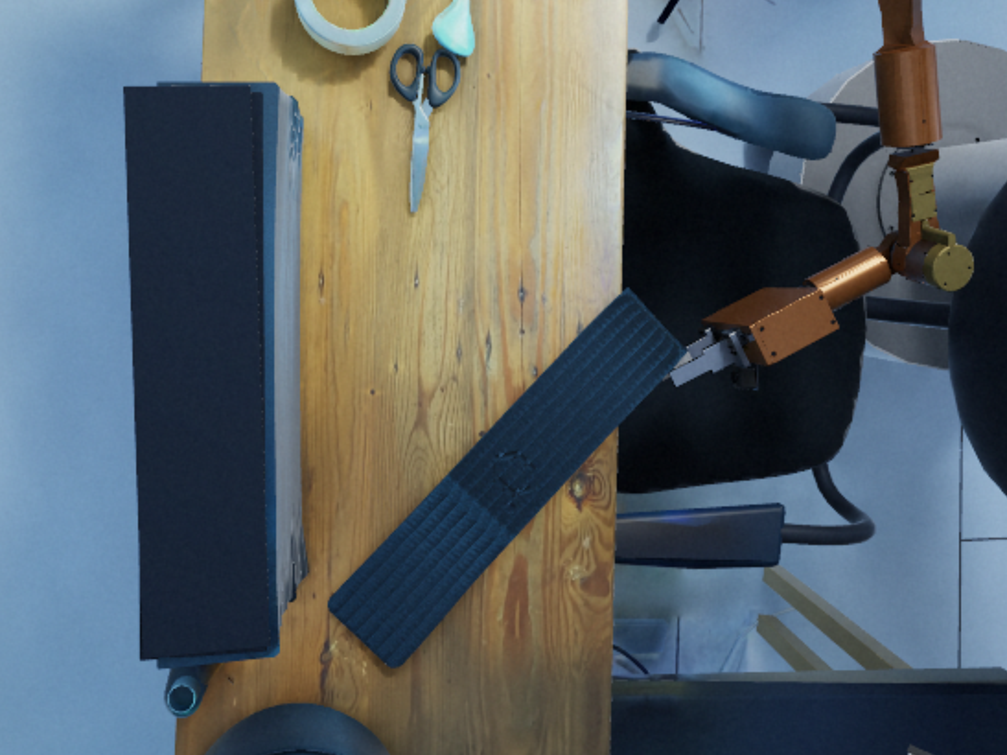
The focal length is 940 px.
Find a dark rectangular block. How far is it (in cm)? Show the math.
Location: (196, 391)
Endpoints: (186, 86), (206, 653)
Size in pixels = √((206 - 186)² + (653 - 86)²) = 567 px
Real size ≈ 42.9 cm
Distance = focal length · real size / size in pixels = 940 · 42.9 / 567 = 71.1 cm
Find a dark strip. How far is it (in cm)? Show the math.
Location: (578, 407)
Endpoints: (359, 638), (659, 321)
Size in pixels = √((659 - 359)² + (638 - 321)²) = 436 px
Real size ≈ 42.8 cm
Distance = focal length · real size / size in pixels = 940 · 42.8 / 436 = 92.3 cm
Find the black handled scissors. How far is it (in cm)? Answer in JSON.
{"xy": [420, 151], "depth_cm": 92.7}
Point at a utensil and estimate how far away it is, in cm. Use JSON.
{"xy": [453, 35], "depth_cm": 91.8}
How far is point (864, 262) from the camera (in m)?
0.991
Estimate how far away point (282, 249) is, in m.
0.778
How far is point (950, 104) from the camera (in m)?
1.530
